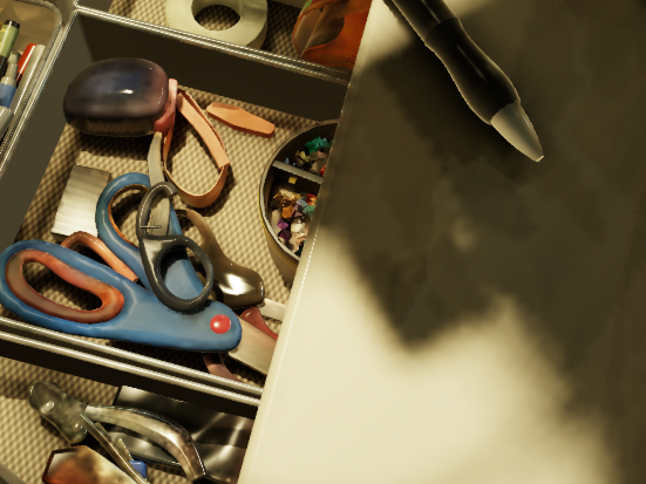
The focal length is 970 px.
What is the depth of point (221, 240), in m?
0.470
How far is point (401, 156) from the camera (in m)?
0.275
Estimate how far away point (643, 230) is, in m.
0.272
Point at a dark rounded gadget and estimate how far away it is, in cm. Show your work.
Position in the image: (87, 100)
Opposite edges: (63, 97), (169, 97)
Apparent span = 169 − 63 = 106 px
True span ≈ 5.0 cm
Distance from the camera = focal length × true span / apparent span = 970 × 5.0 / 106 = 45.8 cm
